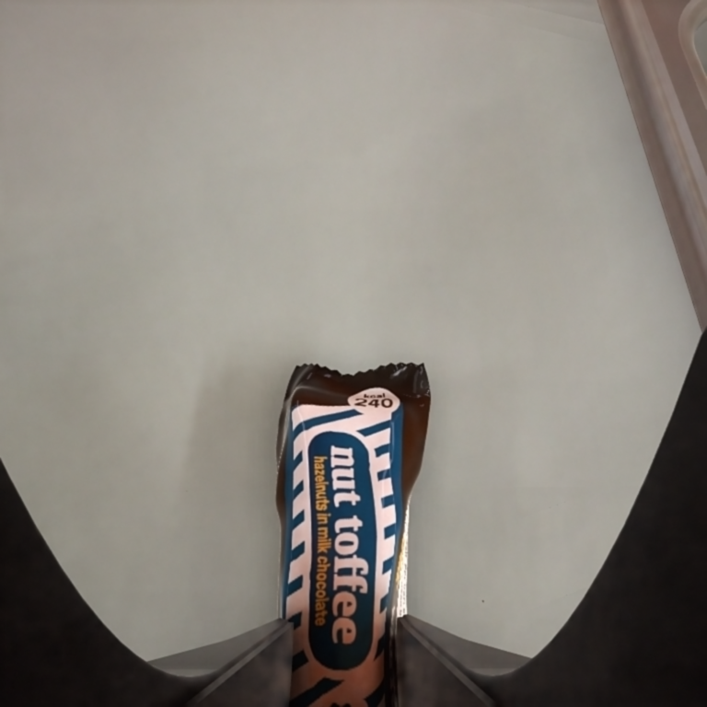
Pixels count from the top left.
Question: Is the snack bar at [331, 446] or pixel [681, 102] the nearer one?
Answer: The snack bar at [331, 446] is the nearer one.

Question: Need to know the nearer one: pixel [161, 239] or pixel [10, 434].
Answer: Pixel [10, 434] is in front.

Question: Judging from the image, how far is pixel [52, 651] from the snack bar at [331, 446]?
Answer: Roughly 9.8 cm in a straight line.

